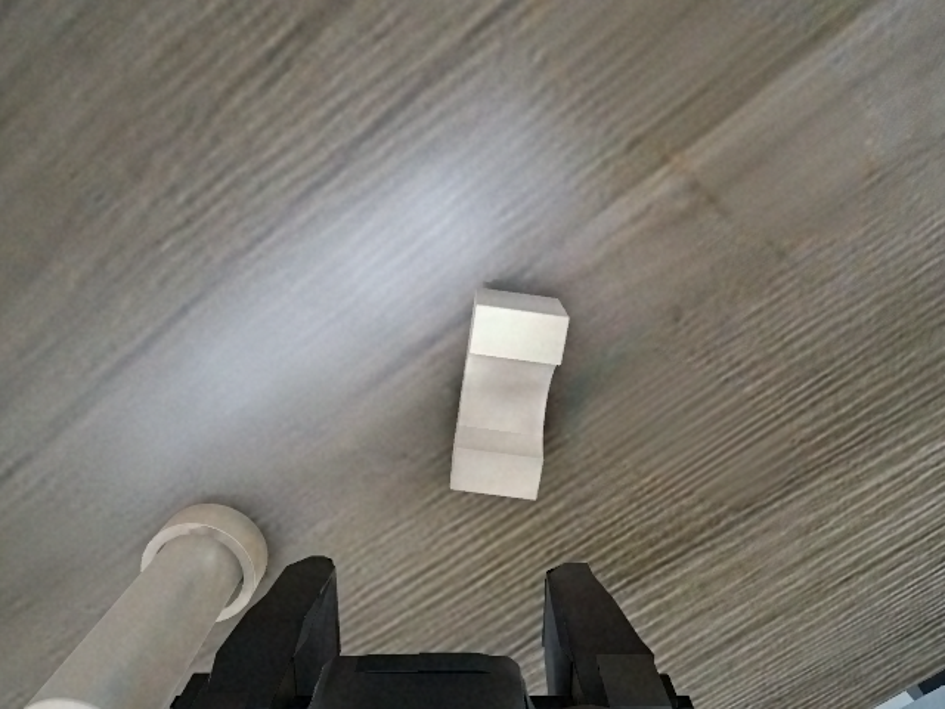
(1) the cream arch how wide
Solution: 2.8 cm
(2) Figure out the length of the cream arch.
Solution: 6.5 cm
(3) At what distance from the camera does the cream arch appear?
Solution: 18.9 cm
